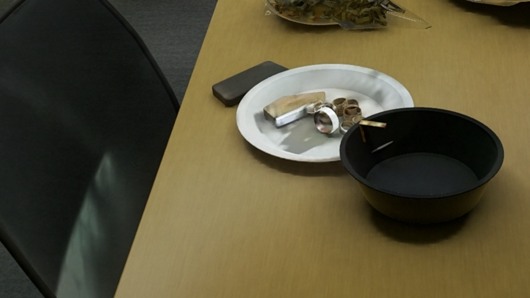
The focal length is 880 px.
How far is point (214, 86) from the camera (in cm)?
126.6
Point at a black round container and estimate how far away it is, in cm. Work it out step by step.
Location: (426, 178)
Opposite edges: (343, 165), (501, 165)
Size in the image = 501 - 343 = 158 px
True size: about 16.8 cm
Depth = focal length * true size / size in the image = 880 * 16.8 / 158 = 93.6 cm
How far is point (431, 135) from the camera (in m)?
1.074
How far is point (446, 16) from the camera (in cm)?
136.6
